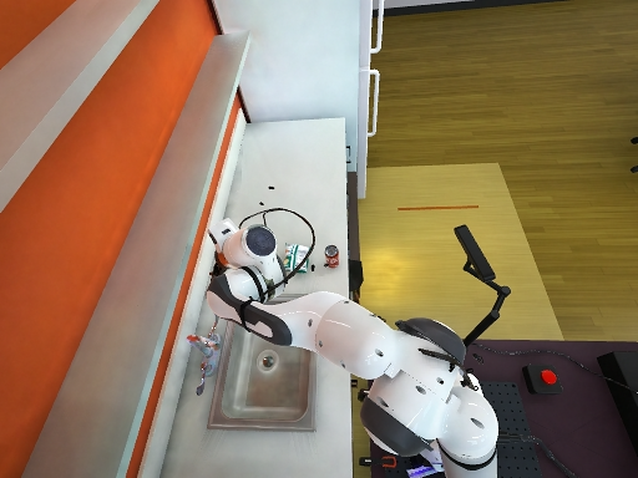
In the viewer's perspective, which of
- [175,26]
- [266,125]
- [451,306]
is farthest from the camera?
[451,306]

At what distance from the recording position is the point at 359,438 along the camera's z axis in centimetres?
172.9

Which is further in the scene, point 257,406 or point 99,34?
point 257,406

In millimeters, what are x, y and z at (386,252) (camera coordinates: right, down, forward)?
(502, 97, 2348)

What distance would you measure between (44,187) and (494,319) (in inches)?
44.37

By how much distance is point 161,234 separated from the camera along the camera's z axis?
2.918 feet

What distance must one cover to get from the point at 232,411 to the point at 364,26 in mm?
1755

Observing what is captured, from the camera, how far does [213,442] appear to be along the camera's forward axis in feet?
3.410

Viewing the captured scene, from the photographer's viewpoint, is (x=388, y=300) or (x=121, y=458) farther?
(x=388, y=300)

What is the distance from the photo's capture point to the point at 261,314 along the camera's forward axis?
1.900ft

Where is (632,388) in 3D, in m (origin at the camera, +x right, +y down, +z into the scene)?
(0.956, 0.458, 0.969)

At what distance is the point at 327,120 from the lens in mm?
1899

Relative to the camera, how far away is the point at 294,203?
156.6cm

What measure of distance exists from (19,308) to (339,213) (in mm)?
1148

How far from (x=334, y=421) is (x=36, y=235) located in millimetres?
953

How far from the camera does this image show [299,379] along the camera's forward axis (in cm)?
122.7

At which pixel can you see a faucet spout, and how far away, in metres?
[212, 344], 1.003 metres

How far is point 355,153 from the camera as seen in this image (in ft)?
7.061
